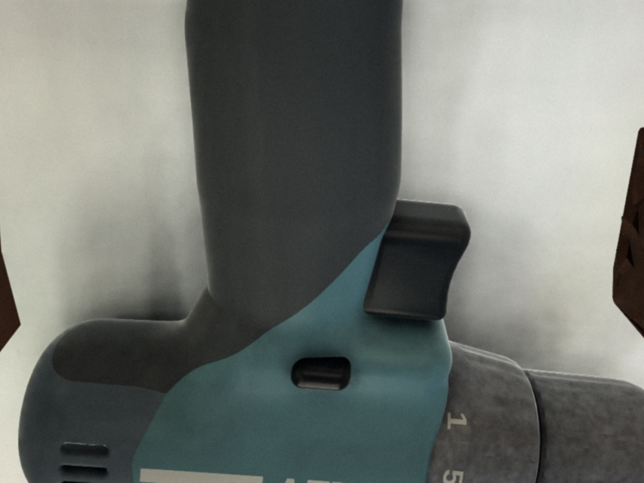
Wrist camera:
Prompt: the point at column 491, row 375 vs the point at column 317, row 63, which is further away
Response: The point at column 491, row 375 is more distant.

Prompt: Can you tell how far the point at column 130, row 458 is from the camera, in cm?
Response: It's 17.9 centimeters away.

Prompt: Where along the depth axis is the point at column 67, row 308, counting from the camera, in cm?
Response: Looks like 22.1 centimeters.

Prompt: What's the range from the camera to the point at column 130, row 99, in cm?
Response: Somewhere near 18.6 centimeters.

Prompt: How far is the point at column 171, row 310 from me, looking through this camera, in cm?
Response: It's roughly 22.4 centimeters from the lens.

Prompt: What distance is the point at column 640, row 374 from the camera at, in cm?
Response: About 25.0 centimeters.

